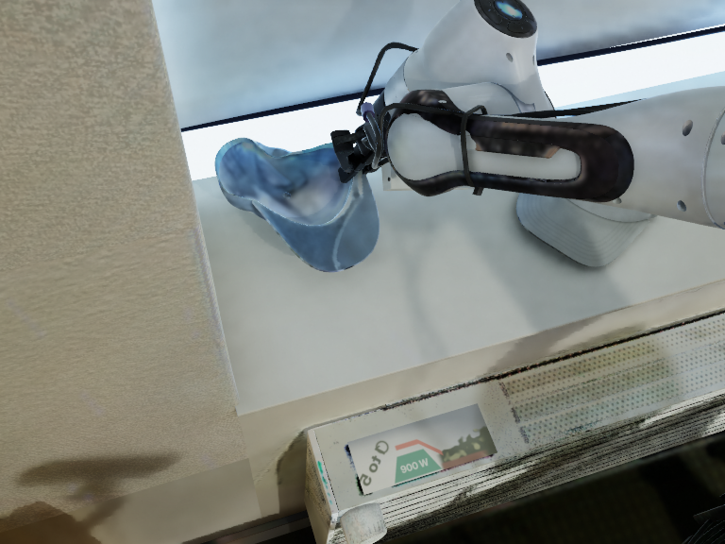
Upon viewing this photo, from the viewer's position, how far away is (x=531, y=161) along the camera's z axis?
643 millimetres

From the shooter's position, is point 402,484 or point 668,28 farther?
point 668,28

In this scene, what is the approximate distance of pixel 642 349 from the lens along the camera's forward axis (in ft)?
3.981

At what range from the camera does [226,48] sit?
0.961 meters

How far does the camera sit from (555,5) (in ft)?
3.554

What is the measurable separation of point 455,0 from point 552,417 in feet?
1.979

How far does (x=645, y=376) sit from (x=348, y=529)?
0.505m

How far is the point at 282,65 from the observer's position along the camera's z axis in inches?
40.27

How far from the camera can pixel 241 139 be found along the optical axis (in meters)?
1.020

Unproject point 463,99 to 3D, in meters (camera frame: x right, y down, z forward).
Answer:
(0.094, -0.160, 0.725)

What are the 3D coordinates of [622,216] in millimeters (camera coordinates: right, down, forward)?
(363, -77, 1090)

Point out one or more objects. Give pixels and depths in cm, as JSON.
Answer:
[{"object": "blue cap", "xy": [338, 234], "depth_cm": 99.9}]

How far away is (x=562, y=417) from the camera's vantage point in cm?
114.8

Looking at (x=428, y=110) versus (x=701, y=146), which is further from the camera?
(x=428, y=110)

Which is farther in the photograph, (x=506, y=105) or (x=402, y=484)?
(x=402, y=484)

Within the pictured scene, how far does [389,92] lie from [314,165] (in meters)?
0.238

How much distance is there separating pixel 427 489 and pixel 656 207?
2.129ft

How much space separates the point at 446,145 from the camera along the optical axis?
0.698 meters
